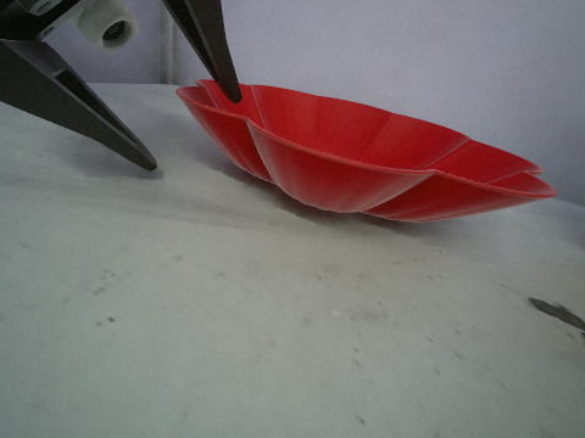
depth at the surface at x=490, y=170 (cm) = 21.0
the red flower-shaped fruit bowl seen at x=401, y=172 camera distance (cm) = 9.8
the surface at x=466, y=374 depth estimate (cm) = 9.4
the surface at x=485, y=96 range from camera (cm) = 35.3
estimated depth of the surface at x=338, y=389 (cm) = 7.6
